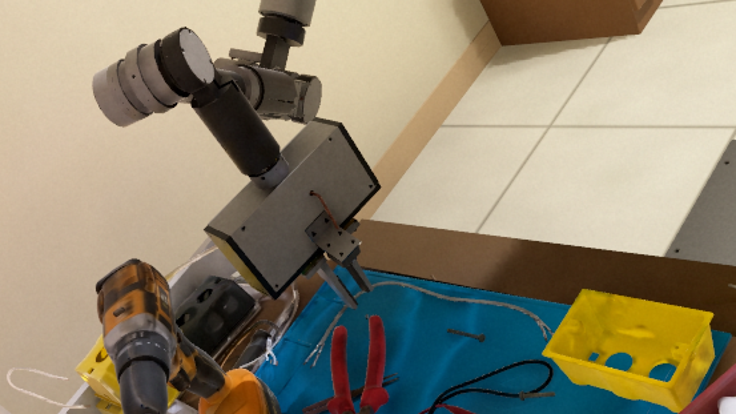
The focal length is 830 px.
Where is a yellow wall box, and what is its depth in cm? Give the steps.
Pixel: (658, 344)
Endpoints: (616, 395), (644, 299)
Size in pixels = sqrt((644 - 616)**2 + (395 - 299)**2) = 100 px
Physical size ~ 7.7 cm
Depth = focal length * physical size / size in pixels = 830 * 7.7 / 100 = 63.9 cm
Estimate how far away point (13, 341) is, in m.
1.908
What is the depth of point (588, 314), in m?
0.688
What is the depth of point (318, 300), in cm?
94.7
